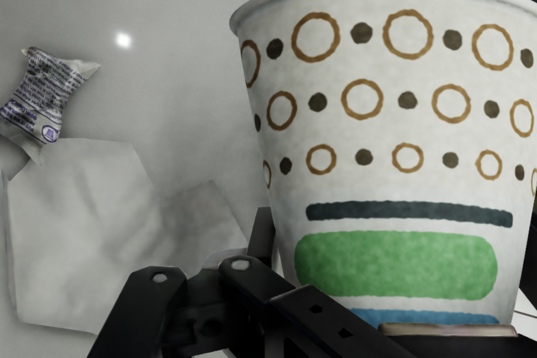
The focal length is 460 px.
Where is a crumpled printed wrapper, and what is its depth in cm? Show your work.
Pixel: (20, 124)
Edges: (11, 141), (61, 57)
Span in pixels = sqrt((61 - 11)^2 + (141 - 57)^2) = 98 px
Real span: about 4.7 cm
Distance = focal length * real span / span in pixels = 460 * 4.7 / 98 = 22.1 cm
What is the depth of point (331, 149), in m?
0.124
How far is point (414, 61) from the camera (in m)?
0.125
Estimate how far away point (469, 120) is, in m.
0.126
